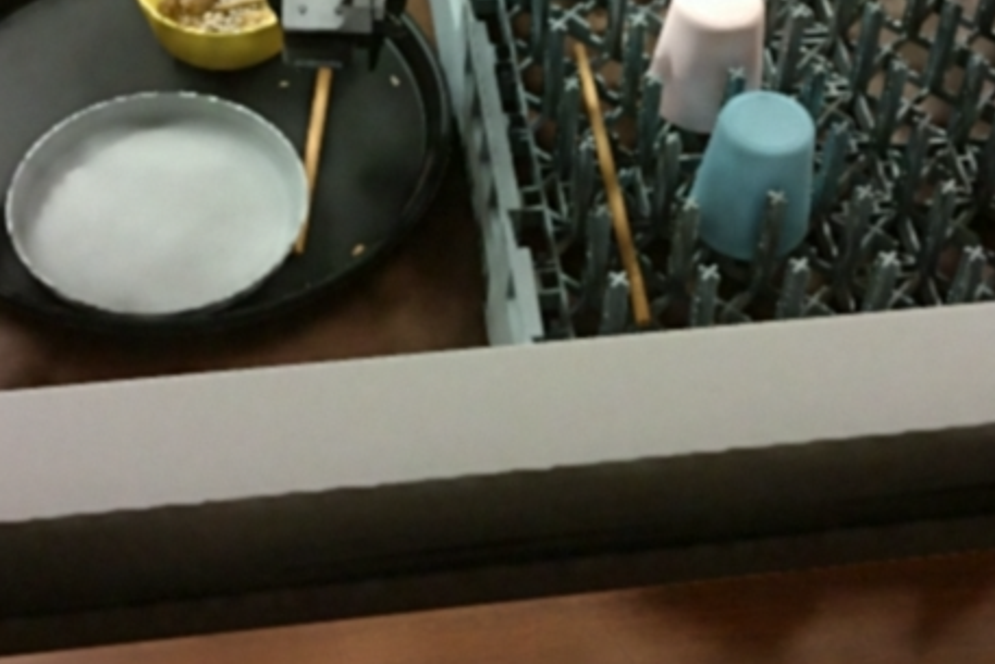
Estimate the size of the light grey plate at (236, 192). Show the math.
Physical size ≈ 18.5 cm
Edges: (6, 206), (306, 206)
Apparent size = 306 − 6 = 300 px
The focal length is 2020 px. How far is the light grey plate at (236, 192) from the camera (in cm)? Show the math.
Distance from the camera = focal length × physical size ÷ apparent size = 2020 × 18.5 ÷ 300 = 124.6 cm
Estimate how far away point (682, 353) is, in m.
0.743
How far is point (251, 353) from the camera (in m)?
1.209
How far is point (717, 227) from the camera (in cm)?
124.0
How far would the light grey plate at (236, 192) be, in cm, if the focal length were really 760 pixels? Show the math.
Distance from the camera = focal length × physical size ÷ apparent size = 760 × 18.5 ÷ 300 = 46.9 cm
